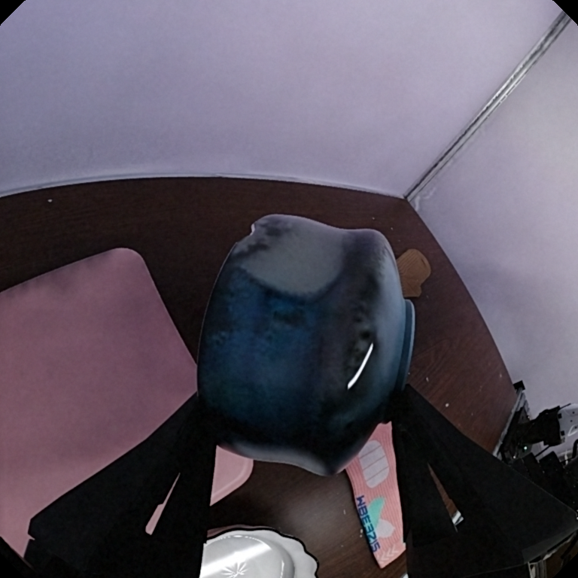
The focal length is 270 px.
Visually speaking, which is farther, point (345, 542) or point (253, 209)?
point (253, 209)

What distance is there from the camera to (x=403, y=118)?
19.81 inches

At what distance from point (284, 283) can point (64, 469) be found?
186mm

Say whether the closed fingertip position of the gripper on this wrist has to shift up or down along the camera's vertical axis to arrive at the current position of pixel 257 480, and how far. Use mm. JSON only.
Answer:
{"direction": "down", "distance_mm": 153}

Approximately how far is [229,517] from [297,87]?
592mm

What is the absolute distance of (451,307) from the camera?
557 millimetres

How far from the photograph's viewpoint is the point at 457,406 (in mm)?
401

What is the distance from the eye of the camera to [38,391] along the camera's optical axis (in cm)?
11.7

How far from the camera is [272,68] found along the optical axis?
0.319 meters

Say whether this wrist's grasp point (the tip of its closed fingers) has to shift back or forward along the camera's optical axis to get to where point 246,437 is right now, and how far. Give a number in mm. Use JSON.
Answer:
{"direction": "back", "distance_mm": 19}

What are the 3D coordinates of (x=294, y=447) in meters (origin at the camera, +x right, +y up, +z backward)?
(0.002, -0.049, -0.074)

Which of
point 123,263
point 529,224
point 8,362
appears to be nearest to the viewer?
point 8,362

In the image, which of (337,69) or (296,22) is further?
(337,69)

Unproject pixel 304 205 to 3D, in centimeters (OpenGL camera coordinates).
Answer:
(2.9, 16.0, -49.6)

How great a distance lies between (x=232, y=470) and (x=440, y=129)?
2.746ft

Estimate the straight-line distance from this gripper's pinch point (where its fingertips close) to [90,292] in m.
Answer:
0.182

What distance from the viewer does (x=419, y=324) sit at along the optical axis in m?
0.464

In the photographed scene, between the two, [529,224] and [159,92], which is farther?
[529,224]

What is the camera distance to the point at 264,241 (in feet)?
0.278

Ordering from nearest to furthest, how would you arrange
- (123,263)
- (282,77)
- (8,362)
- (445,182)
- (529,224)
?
(8,362) < (123,263) < (282,77) < (529,224) < (445,182)

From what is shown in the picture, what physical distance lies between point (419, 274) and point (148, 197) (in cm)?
55.0

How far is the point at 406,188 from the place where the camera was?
0.795 m

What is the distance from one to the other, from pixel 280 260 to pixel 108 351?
6.16 inches

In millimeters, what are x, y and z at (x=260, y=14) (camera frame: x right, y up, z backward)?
(-39, 371, -228)

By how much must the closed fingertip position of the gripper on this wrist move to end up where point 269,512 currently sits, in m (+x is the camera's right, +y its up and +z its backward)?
(-0.026, -0.187, -0.113)

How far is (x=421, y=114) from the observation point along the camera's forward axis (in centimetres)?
50.2

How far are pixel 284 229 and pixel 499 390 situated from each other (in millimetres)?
717
